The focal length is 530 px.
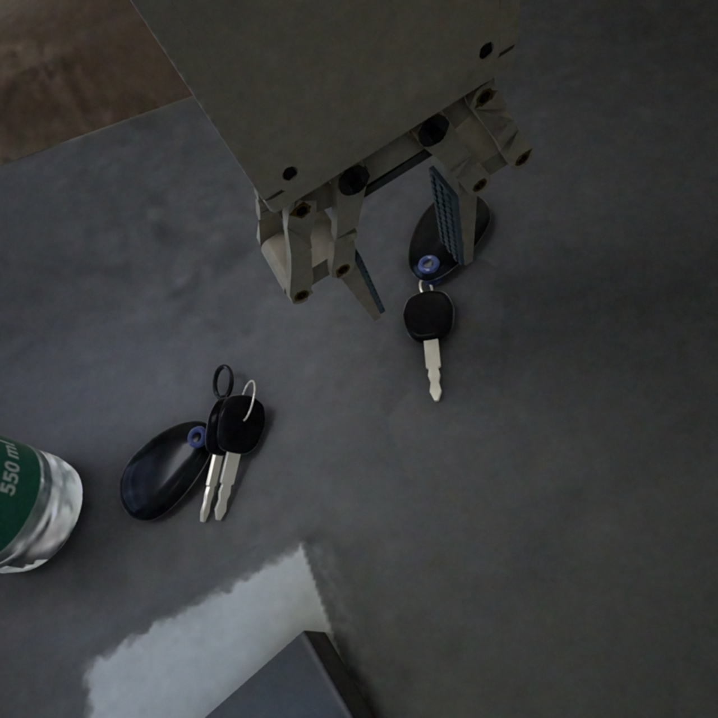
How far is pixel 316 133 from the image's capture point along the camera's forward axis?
0.14 meters

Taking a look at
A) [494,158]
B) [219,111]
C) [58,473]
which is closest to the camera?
[219,111]

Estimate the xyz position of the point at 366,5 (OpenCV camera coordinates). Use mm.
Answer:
(2, -76, 114)

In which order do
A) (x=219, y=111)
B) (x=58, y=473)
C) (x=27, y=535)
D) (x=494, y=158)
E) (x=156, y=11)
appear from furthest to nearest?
1. (x=58, y=473)
2. (x=27, y=535)
3. (x=494, y=158)
4. (x=219, y=111)
5. (x=156, y=11)

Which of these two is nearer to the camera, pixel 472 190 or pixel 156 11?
pixel 156 11

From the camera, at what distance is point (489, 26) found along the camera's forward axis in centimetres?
13.4

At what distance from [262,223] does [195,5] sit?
0.340 ft

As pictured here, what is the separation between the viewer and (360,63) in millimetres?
125

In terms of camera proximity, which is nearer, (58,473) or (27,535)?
(27,535)

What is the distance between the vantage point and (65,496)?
0.955ft

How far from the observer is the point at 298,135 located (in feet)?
0.44

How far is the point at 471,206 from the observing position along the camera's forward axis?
0.22 m

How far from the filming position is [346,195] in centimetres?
16.5

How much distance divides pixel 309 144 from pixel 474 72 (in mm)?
50

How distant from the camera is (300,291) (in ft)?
0.65

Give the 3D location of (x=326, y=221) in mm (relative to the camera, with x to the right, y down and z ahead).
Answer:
(-13, -52, 202)

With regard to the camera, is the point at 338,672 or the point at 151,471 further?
the point at 151,471

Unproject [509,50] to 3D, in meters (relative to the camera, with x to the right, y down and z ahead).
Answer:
(0.041, -0.084, 0.144)

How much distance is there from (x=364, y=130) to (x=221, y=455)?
19.6 cm

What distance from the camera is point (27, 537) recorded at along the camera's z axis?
0.27 metres

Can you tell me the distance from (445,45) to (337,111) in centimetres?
3.1

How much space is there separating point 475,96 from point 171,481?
0.757 ft
